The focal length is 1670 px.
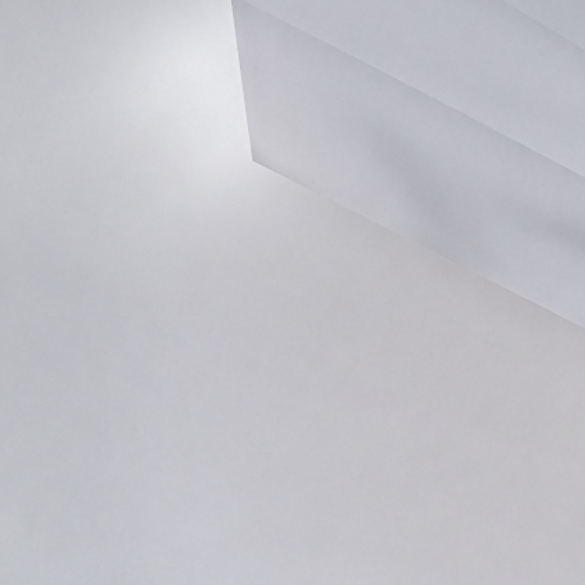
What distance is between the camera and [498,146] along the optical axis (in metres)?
0.193

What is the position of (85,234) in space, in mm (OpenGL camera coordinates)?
(-40, 11, -323)

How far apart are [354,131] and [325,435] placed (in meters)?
0.106

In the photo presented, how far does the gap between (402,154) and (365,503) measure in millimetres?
115

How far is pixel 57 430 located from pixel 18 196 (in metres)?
0.058

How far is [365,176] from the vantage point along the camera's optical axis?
21.3cm

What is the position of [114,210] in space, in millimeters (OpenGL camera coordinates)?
(-33, 15, -313)

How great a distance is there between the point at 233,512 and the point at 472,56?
16.8 cm

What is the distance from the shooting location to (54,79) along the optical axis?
1.006 feet

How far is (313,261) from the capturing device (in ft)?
0.933

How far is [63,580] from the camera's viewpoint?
39.1 cm

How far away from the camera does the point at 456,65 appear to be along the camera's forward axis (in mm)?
186

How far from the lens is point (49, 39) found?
0.302 m

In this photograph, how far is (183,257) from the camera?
30.6 cm

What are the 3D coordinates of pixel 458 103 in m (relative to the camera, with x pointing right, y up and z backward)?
(0.019, 0.021, -0.190)

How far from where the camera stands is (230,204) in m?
0.291
